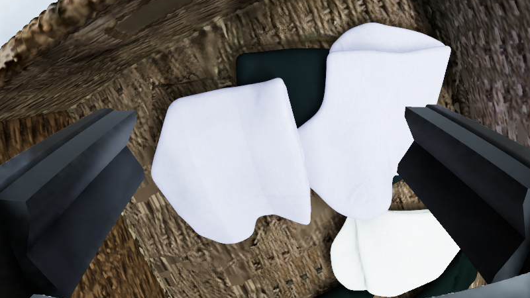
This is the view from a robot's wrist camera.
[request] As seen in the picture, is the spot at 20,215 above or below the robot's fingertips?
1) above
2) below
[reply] 2) below
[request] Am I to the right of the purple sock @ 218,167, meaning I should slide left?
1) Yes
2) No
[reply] 1) Yes
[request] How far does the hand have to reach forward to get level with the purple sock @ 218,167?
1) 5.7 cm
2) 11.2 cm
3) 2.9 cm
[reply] 1) 5.7 cm
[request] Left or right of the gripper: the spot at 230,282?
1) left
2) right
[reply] 1) left
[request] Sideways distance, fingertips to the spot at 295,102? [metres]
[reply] 0.017 m to the right
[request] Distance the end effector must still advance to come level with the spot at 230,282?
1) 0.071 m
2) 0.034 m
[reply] 1) 0.071 m
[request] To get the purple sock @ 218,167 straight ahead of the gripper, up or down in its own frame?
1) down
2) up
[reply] 1) down
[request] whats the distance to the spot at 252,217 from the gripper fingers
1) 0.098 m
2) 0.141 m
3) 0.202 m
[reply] 1) 0.098 m
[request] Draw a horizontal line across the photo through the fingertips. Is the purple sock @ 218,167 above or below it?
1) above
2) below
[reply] 2) below
